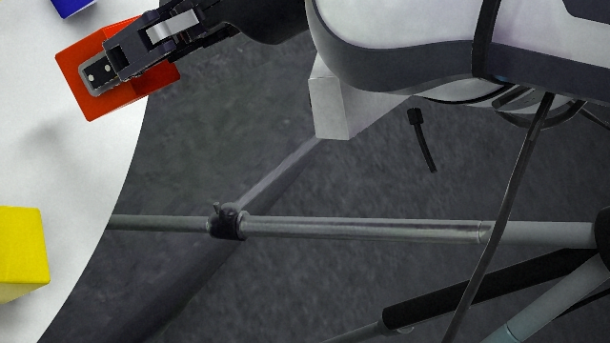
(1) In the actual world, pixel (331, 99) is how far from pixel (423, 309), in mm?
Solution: 660
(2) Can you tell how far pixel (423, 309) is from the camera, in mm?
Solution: 1281
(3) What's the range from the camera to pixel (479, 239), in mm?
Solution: 1207
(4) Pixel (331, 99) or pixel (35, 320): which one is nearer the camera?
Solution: pixel (331, 99)
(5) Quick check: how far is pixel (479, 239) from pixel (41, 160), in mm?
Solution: 515
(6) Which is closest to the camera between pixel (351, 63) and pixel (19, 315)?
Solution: pixel (351, 63)
